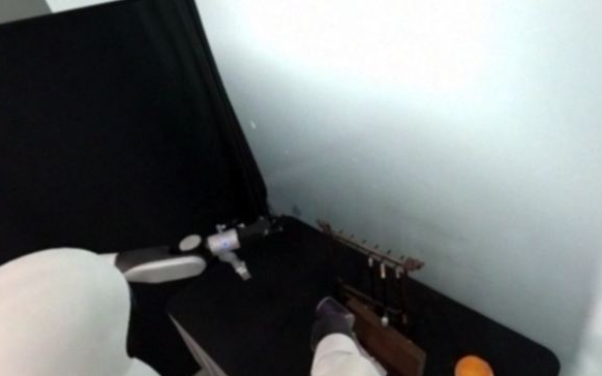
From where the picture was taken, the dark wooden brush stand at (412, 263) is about 0.86m away.
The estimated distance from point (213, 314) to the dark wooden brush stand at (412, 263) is 0.79m.
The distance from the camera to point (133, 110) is 1.34m.
